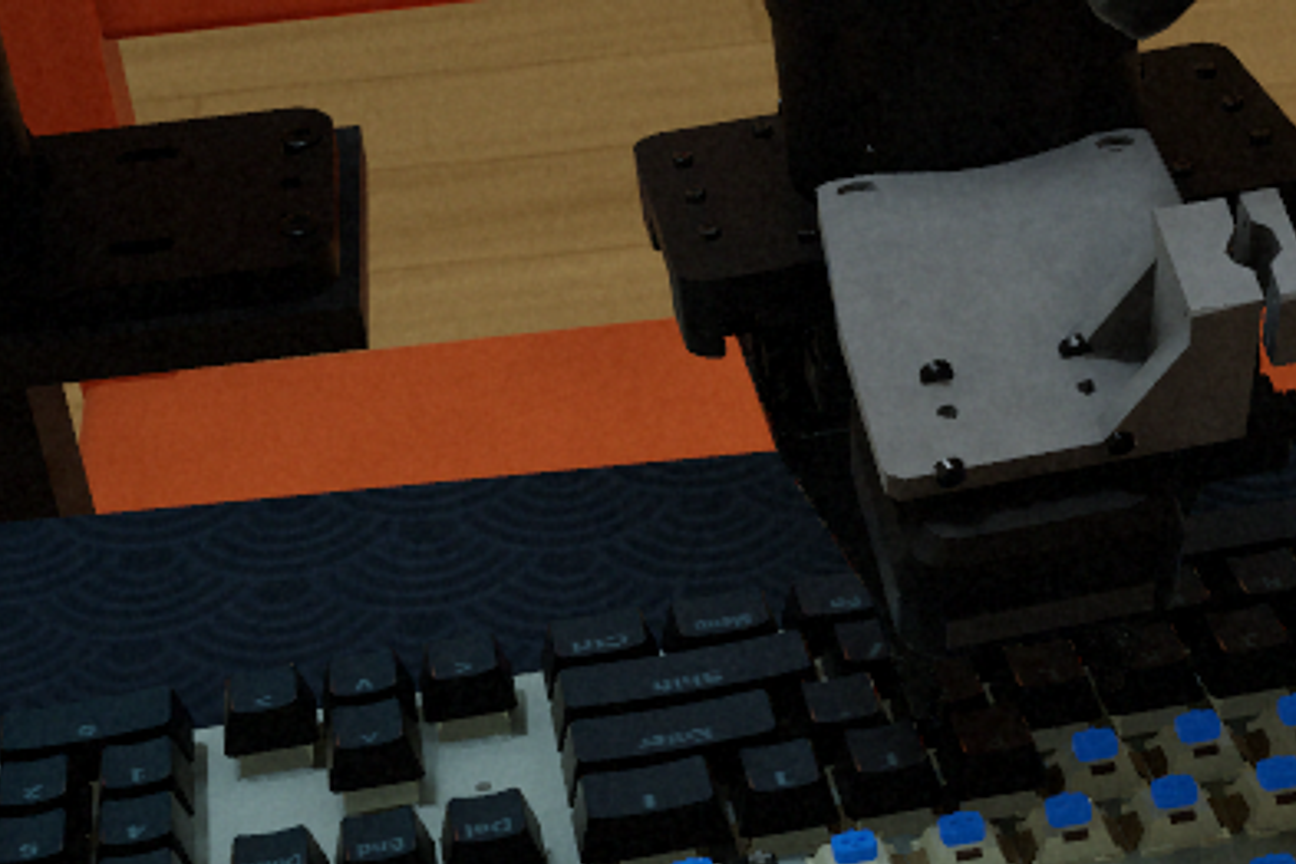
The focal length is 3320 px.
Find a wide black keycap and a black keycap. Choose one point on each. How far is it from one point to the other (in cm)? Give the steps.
Wide black keycap: pixel (611, 812), depth ≈ 57.7 cm
Black keycap: pixel (977, 760), depth ≈ 58.1 cm
Difference across the image ≈ 6.4 cm
Depth difference = 58.1 − 57.7 = 0.4 cm
Straight-line distance = √(difference across the image² + depth difference²) = √(6.4² + 0.4²) = 6.4 cm
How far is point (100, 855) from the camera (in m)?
0.586
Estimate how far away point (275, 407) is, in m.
1.356
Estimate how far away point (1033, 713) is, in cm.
60.1
